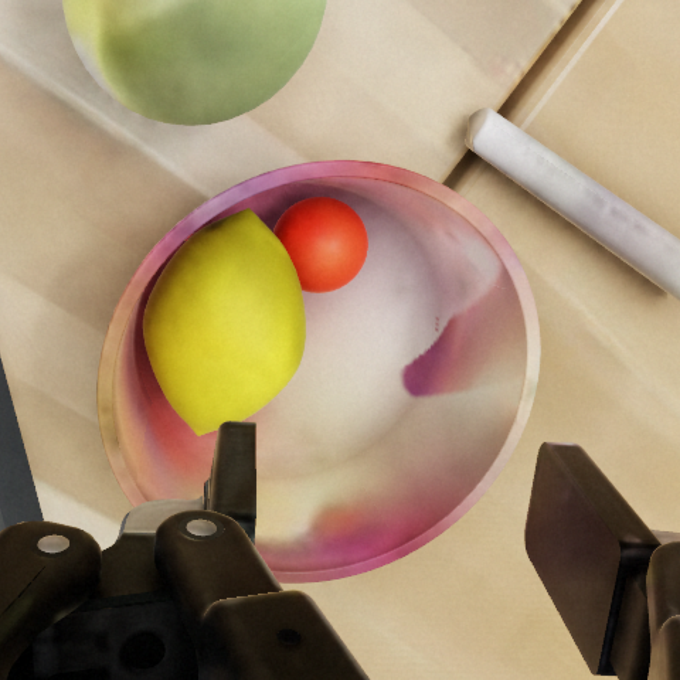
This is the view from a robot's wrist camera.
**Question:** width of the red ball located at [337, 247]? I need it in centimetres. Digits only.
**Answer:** 2.3

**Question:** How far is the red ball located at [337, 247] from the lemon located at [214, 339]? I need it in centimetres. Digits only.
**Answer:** 4.4

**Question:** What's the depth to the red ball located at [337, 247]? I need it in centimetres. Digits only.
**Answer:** 25.5

